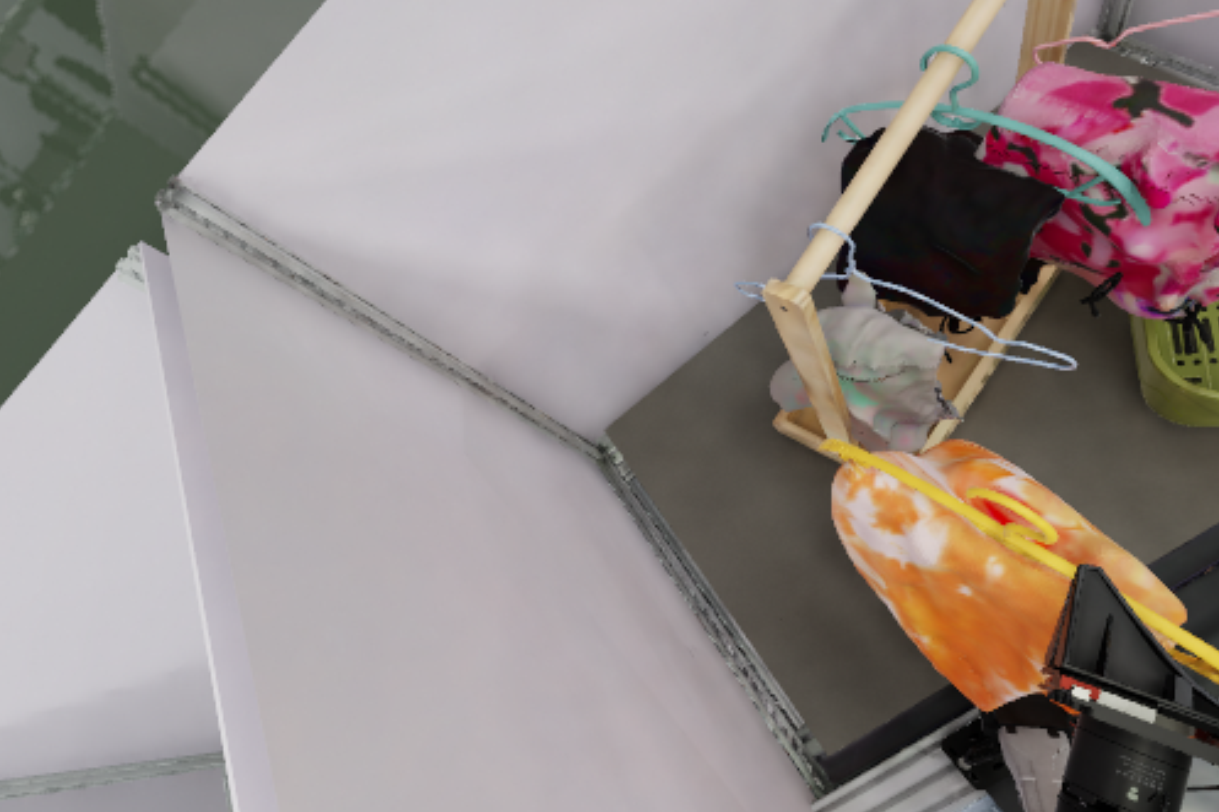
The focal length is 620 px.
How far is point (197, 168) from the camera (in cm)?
62.4
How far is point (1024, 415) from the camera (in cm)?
97.7
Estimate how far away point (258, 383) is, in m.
0.55
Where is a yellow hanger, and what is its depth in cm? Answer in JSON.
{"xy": [1033, 553], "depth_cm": 47.9}
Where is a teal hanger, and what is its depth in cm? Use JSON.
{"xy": [1134, 204], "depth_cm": 62.0}
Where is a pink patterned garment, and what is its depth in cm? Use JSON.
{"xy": [1203, 153], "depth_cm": 57.3}
